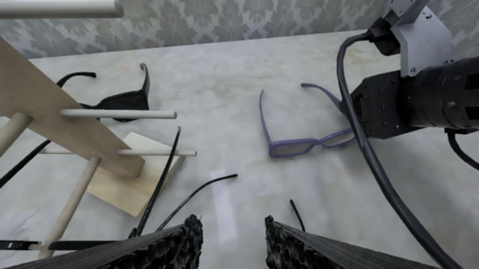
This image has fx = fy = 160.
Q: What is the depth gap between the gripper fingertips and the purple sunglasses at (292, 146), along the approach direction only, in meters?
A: 0.138 meters.
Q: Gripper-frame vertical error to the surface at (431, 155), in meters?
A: 0.018 meters up.
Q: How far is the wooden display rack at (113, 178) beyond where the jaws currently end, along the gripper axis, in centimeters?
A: 12.3 centimeters.
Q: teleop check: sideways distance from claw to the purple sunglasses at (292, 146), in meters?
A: 0.074 meters to the right.
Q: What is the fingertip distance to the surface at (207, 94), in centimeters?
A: 27.3 centimeters.
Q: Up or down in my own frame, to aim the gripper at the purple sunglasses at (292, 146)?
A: Up.
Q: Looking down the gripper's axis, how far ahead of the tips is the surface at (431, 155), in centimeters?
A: 16.3 centimeters.
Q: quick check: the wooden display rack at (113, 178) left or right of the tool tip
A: Left.
